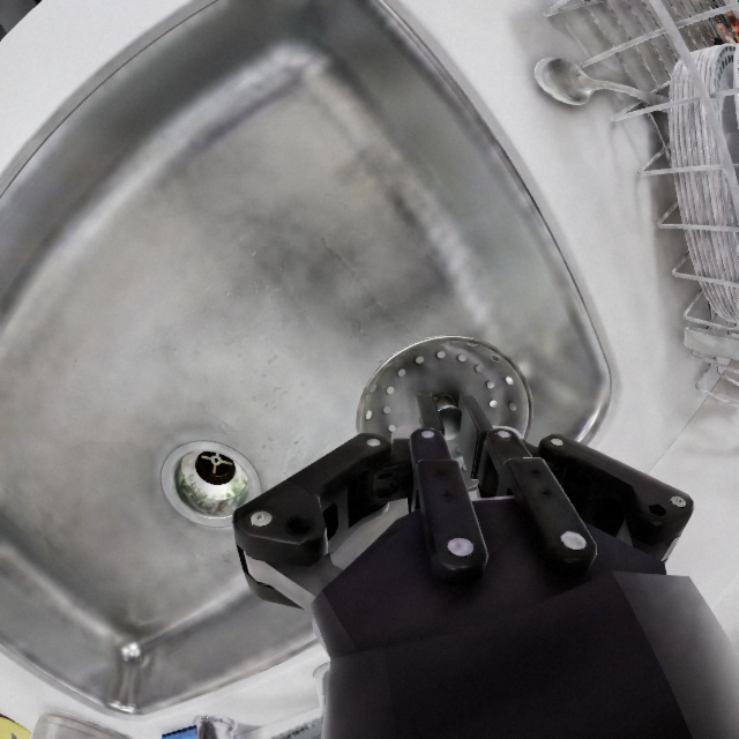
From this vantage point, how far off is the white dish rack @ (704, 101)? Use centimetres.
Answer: 10.8 cm.
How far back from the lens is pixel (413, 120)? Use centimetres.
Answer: 24.1 cm.
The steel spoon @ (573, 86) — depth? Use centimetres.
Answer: 18.1 cm.
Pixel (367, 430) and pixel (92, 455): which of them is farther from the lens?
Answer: Pixel (92, 455).
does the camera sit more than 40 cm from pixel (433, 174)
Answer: No.
